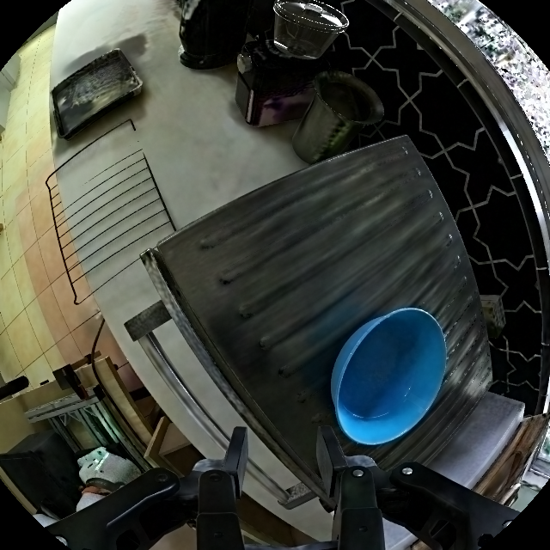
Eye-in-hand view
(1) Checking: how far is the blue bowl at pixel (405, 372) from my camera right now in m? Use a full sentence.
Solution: The blue bowl has a depth from the camera of 0.193m.
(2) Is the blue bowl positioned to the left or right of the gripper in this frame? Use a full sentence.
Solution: In the photo, the blue bowl is found to the right of the gripper.
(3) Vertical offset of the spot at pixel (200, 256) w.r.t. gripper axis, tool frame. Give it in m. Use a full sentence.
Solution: Relative to where the jaws point in the wrist view, the spot at pixel (200, 256) is 0.106m up.
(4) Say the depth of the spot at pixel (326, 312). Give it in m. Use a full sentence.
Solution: The camera's distance to the spot at pixel (326, 312) comes out to 0.182m.
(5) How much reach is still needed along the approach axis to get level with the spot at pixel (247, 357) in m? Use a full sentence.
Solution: The spot at pixel (247, 357) lies ahead of the gripper tips, along the gripper axis, by 0.060m.
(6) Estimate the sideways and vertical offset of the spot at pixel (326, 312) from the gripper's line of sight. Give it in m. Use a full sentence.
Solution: Pointing the fingers straight at the spot at pixel (326, 312) calls for a shift of 0.036m right and 0.064m up.
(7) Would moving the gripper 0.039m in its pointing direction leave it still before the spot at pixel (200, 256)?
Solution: Yep.
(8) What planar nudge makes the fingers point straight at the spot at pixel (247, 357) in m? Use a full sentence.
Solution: In the wrist camera view, aligning the jaws with the spot at pixel (247, 357) takes a move of 0.025m left and 0.032m up.
